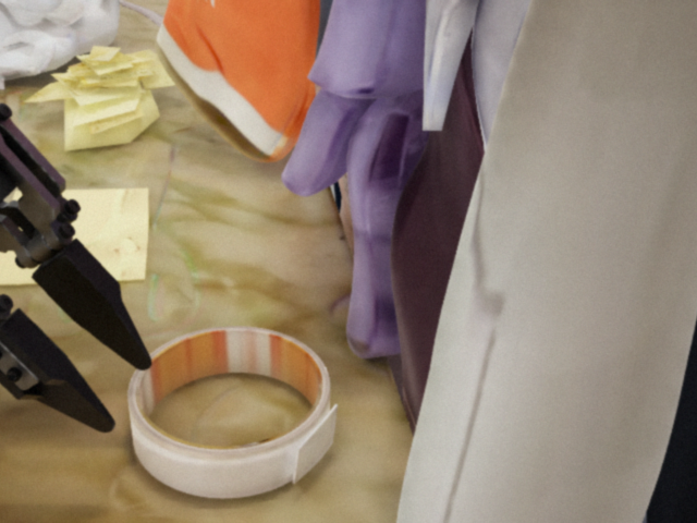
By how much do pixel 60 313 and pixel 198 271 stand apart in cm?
7.7

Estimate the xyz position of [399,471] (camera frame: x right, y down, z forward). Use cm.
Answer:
(2.2, 8.9, 41.6)

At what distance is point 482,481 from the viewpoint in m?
0.23

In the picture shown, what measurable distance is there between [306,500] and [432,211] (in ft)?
0.42

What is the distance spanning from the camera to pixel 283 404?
0.45m

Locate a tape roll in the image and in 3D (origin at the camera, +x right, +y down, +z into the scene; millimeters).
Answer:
(259,344), at (-41, 39, 458)

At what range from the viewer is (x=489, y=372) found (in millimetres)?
214

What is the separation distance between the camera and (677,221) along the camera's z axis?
8.50 inches

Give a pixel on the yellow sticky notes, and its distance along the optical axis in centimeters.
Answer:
[98, 126], 65.7 centimeters

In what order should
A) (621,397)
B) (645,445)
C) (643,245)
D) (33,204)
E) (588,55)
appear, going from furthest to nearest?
(33,204) > (645,445) > (621,397) > (643,245) > (588,55)

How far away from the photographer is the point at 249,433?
0.43m

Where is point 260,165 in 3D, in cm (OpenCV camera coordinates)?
(-5.8, -6.4, 65.3)

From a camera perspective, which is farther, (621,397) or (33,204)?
(33,204)

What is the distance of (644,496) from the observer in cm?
28.6

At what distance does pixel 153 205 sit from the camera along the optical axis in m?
0.60

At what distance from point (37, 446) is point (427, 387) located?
253mm

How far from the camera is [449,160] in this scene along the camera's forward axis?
37.9 centimetres

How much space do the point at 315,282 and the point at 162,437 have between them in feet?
0.54

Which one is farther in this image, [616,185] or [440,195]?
[440,195]
